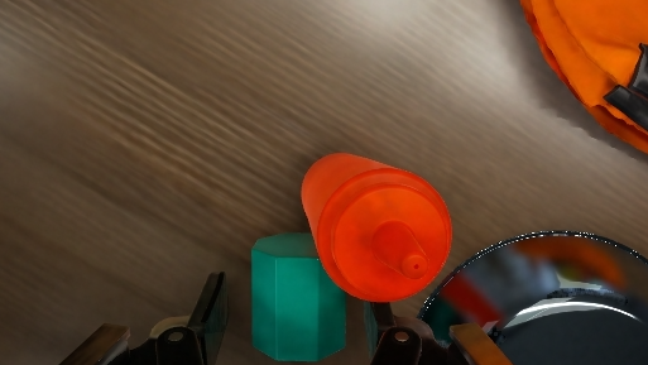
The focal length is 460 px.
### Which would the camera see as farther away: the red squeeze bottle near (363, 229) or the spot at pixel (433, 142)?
The spot at pixel (433, 142)

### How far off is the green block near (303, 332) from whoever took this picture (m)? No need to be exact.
Roughly 0.17 meters

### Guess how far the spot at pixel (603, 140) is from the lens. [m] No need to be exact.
Roughly 0.20 meters

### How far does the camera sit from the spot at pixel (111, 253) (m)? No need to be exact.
Roughly 0.20 meters

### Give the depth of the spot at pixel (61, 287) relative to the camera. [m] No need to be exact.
Roughly 0.20 meters

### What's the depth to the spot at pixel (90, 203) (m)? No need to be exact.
Roughly 0.20 meters

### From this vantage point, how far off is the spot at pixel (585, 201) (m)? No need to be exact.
Roughly 0.20 meters

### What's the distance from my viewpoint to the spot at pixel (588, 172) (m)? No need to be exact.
Roughly 0.20 meters

